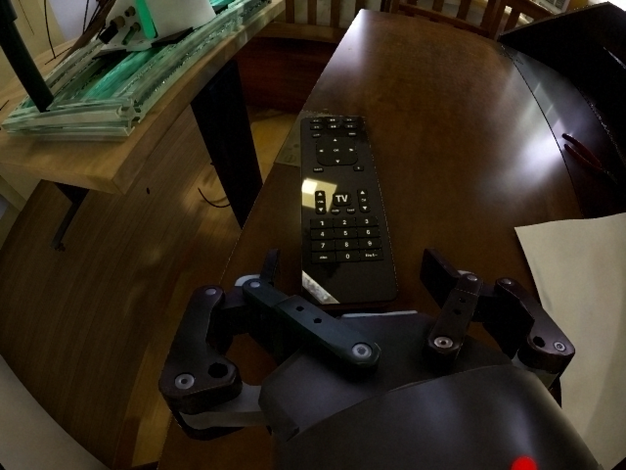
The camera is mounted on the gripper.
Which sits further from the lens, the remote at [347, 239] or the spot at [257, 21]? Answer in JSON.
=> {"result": "spot at [257, 21]"}
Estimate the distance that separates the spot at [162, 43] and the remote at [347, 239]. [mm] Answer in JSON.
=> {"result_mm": 385}
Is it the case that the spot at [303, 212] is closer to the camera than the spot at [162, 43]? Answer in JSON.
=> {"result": true}
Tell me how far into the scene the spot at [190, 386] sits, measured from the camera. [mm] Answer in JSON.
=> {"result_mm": 62}
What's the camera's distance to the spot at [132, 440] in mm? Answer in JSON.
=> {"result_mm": 681}
